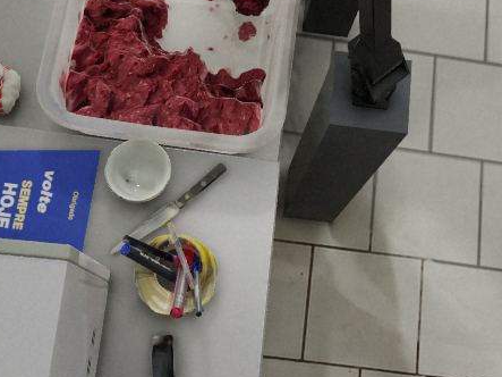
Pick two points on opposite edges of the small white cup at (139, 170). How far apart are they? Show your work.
True size ≈ 10.2 cm
Opposite edges: (105, 170), (170, 170)
Apparent size = 170 − 105 = 65 px
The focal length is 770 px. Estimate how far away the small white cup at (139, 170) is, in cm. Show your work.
Depth = focal length × true size / apparent size = 770 × 10.2 / 65 = 120.8 cm
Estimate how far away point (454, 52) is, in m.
2.381
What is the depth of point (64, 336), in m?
0.946
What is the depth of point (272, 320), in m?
2.105
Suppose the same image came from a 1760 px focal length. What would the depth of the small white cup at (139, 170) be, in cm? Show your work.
Depth = focal length × true size / apparent size = 1760 × 10.2 / 65 = 276.2 cm
